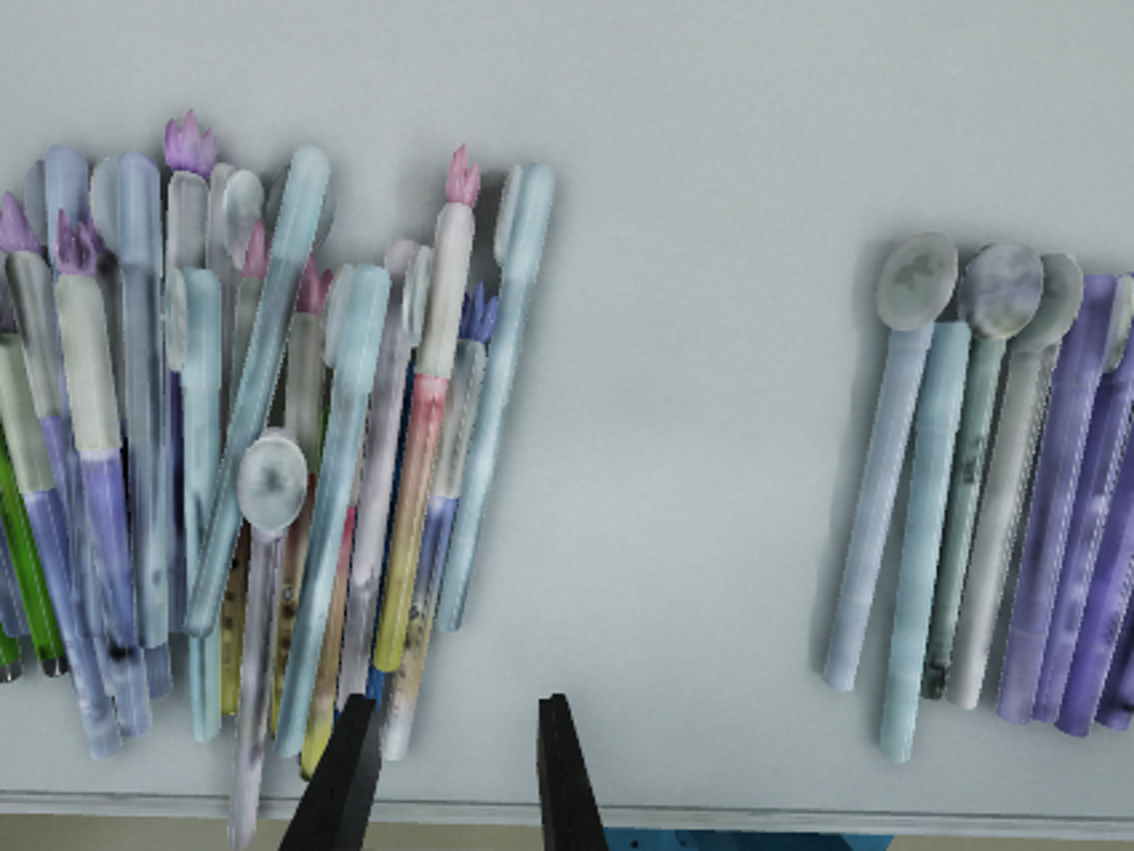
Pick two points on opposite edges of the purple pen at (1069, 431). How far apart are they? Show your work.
Real size ≈ 14.8 cm
Edge pixels: (997, 715), (1110, 274)
Apparent size = √((1110 - 997)² + (715 - 274)²) = 455 px
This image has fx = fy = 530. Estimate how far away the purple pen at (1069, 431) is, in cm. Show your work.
Distance from the camera = focal length × real size / apparent size = 530 × 14.8 / 455 = 17.2 cm
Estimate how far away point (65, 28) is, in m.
0.161
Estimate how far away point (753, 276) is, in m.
0.171
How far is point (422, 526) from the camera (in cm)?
16.8
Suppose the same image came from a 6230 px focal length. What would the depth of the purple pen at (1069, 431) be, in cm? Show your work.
Distance from the camera = focal length × real size / apparent size = 6230 × 14.8 / 455 = 202.6 cm
